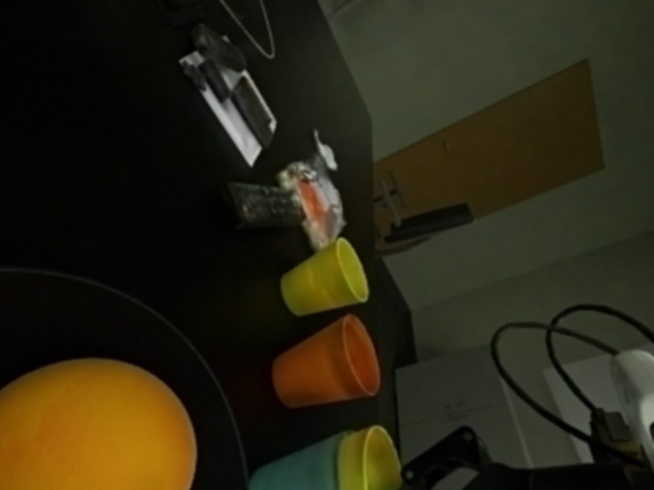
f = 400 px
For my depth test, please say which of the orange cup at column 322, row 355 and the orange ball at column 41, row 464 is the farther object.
the orange cup
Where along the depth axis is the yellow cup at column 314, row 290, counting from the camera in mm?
443 millimetres
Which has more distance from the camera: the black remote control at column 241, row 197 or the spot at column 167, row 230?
the black remote control at column 241, row 197
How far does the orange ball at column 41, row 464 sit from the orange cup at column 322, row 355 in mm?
260 millimetres
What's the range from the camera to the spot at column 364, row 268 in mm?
840 millimetres
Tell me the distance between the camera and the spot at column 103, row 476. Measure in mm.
109 millimetres
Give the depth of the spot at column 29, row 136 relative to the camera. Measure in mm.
253 millimetres
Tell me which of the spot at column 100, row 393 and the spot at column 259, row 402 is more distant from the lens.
the spot at column 259, row 402
